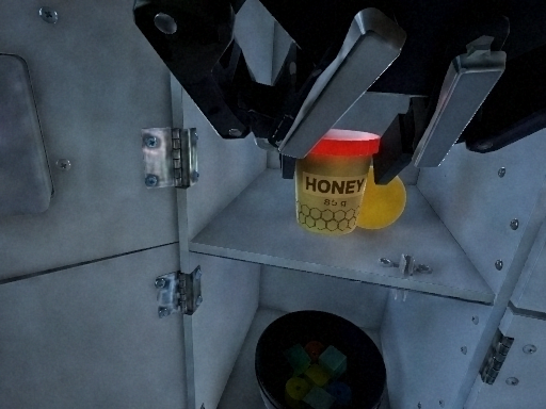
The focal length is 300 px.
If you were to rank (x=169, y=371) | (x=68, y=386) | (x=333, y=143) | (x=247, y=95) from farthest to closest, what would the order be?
(x=169, y=371), (x=68, y=386), (x=333, y=143), (x=247, y=95)

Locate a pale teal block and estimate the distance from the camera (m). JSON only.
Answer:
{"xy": [332, 357], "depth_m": 0.445}

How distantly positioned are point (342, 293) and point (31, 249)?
18.94 inches

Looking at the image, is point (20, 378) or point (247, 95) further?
point (20, 378)

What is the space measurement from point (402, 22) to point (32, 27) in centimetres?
20.2

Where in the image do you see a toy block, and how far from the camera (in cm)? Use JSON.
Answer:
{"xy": [289, 362], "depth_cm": 44.6}

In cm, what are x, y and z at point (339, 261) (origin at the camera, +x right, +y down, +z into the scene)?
(5.4, 4.6, 24.7)

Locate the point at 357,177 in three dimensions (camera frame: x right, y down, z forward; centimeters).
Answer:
(4.5, -1.4, 16.0)

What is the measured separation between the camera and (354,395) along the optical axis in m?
0.43

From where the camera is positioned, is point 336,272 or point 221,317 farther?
point 221,317

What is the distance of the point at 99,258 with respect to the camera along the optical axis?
0.23 metres

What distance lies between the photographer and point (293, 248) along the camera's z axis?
0.26 m

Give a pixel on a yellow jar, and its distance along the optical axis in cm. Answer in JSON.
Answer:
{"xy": [325, 182], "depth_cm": 15.9}

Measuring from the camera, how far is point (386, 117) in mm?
444

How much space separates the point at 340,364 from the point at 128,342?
0.982 feet

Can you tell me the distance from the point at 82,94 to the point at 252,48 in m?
0.22

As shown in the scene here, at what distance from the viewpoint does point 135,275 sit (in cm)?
25.4

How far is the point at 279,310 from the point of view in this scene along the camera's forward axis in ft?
1.99

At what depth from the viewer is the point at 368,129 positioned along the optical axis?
0.46 meters

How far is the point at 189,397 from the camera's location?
33.3 centimetres
